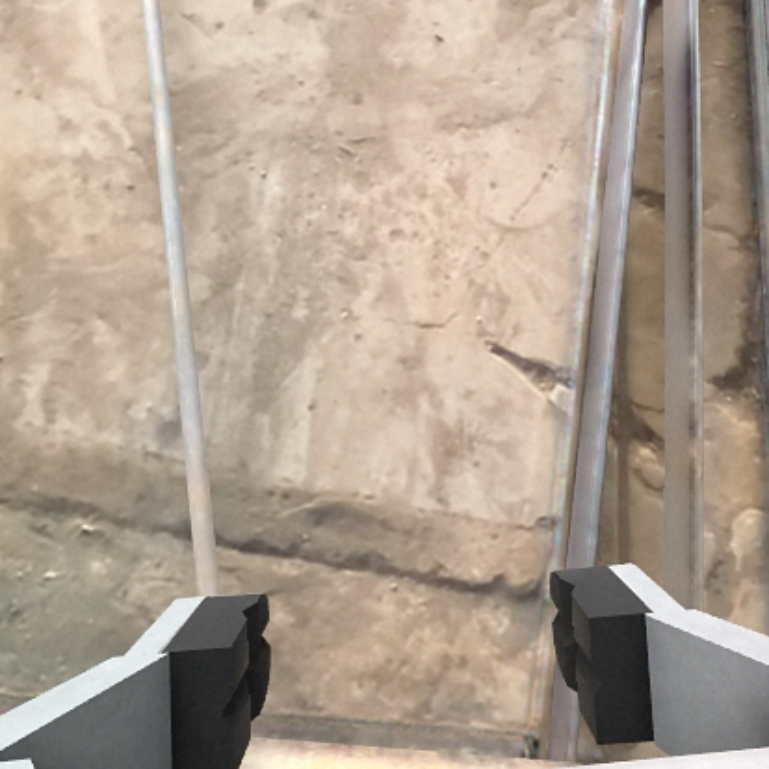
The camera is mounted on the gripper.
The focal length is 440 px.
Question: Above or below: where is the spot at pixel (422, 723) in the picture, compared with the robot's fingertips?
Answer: below

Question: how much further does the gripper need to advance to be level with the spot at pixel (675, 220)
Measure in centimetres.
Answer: 18.7

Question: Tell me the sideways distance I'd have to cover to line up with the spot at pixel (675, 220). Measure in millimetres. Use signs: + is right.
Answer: 173

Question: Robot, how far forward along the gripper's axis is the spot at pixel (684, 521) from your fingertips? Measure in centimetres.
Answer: 16.7

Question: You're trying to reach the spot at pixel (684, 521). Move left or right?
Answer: right

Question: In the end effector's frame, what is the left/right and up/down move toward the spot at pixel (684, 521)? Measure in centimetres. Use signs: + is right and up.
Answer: (16.0, -4.8)

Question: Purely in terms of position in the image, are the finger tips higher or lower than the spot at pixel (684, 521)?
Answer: lower

